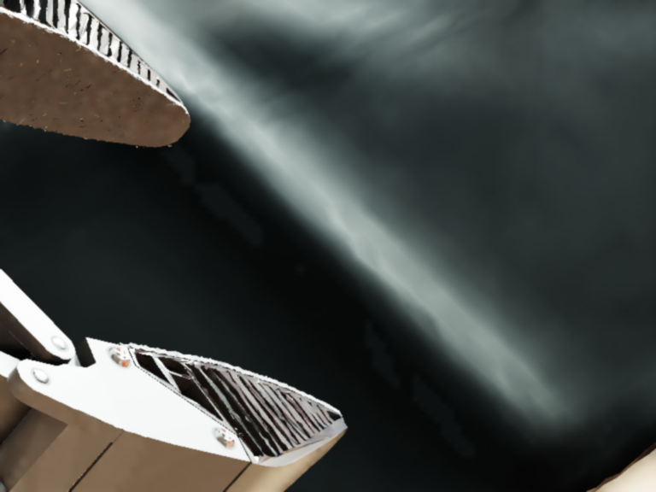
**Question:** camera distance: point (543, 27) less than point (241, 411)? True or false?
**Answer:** False

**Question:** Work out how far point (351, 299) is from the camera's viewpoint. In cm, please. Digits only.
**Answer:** 56.8

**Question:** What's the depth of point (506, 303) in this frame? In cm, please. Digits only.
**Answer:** 57.3

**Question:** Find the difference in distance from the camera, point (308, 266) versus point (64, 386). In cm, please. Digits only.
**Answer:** 18.3

